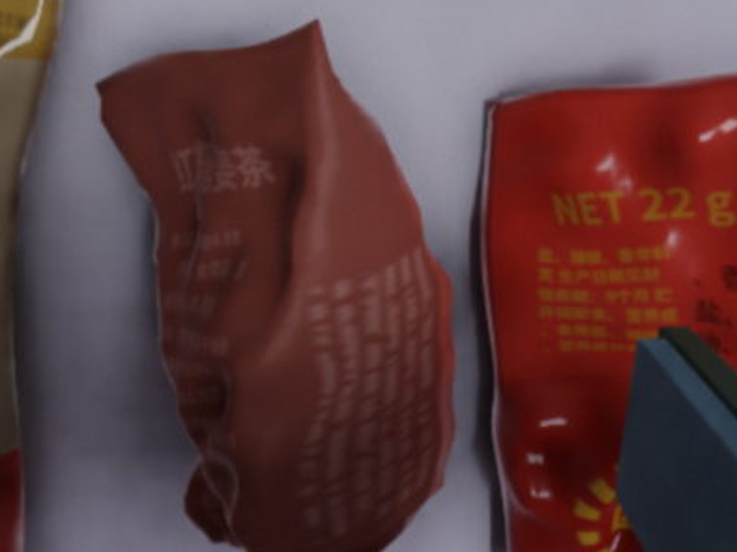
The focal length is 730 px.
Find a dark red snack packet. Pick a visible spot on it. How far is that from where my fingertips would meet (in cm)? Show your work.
Where the fingertips would meet: at (293, 418), depth ≈ 8.8 cm
Dark red snack packet: at (285, 191), depth ≈ 9.6 cm
Ahead = object depth − fingertip depth = 9.6 − 8.8 = 0.8 cm
Right of the fingertips ≈ -0.1 cm
Down from the fingertips ≈ -2.7 cm
Straight-line distance = √(ahead² + right² + down²) = √(0.8² + (-0.1)² + (-2.7)²) = 2.8 cm
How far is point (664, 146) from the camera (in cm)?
11.3
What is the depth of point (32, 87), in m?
0.11
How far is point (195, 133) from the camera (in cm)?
11.0
